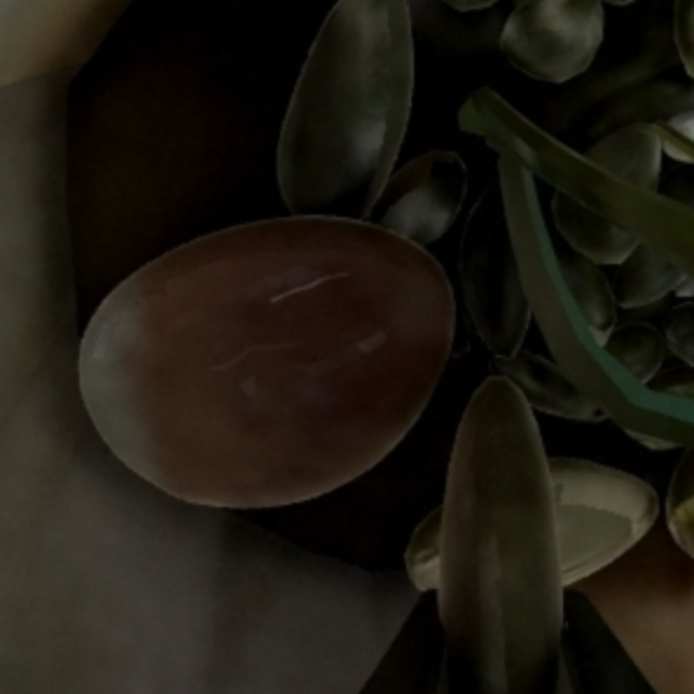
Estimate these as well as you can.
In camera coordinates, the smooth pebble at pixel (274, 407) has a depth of 3.5 inches.
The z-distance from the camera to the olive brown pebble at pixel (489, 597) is 2.7 inches.
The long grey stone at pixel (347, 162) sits 3.0 inches from the camera.
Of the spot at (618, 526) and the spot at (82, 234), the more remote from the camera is the spot at (618, 526).
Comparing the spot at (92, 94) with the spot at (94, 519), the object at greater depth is the spot at (94, 519).
